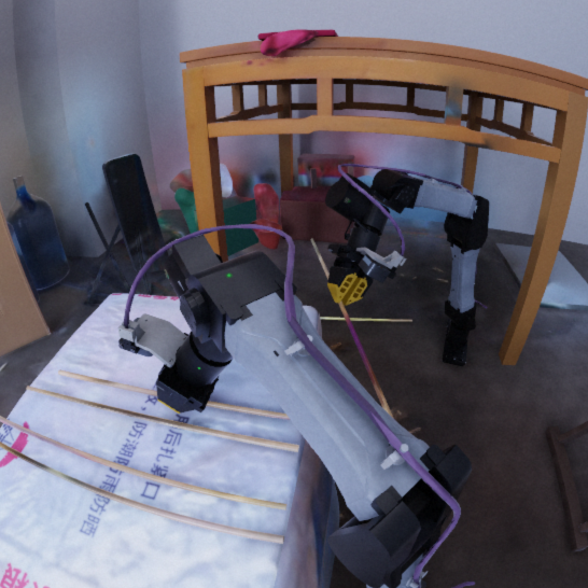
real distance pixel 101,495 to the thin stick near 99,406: 5.8 inches.
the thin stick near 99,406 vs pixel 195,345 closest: Pixel 195,345.
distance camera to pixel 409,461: 8.0 inches.
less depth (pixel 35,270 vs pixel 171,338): Pixel 171,338.
